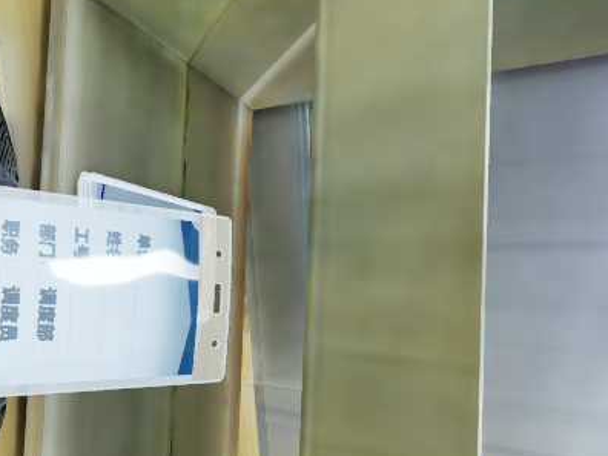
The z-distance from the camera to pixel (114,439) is 0.26 metres.
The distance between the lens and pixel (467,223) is 0.16 metres.
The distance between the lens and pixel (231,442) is 0.37 metres.
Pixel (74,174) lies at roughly 0.24 metres from the camera.
